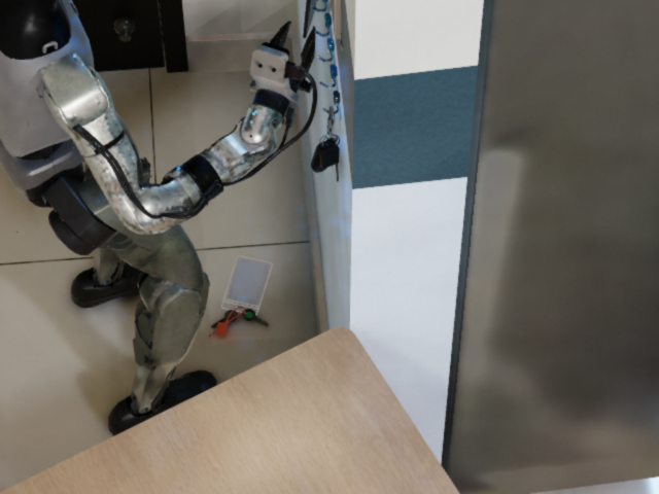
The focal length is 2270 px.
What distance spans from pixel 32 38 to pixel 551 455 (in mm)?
1219

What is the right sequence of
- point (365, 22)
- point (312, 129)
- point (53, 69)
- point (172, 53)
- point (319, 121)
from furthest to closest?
point (172, 53), point (312, 129), point (319, 121), point (53, 69), point (365, 22)

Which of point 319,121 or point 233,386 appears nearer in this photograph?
point 233,386

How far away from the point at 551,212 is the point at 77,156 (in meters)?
0.749

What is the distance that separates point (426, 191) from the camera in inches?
115.62

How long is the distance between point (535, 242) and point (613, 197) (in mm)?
138

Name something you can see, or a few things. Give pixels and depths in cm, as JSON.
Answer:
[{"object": "rectangular card pouch", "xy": [241, 283], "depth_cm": 411.6}, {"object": "keys", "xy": [233, 317], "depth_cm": 407.5}]

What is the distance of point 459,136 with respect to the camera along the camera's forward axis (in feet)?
9.308

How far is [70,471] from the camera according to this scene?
121.25 inches

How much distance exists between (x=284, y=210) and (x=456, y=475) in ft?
2.233

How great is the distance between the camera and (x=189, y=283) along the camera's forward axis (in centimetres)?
366.5

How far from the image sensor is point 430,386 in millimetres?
3396

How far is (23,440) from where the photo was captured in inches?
155.60

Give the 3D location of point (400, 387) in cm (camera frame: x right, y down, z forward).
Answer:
(10.5, 21.0, 339.0)

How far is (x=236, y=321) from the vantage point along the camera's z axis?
407.7 cm

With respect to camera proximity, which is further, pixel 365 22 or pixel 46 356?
pixel 46 356

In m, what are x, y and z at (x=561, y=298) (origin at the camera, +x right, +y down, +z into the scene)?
(0.340, 0.076, 3.322)

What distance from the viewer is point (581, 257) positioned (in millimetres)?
3229
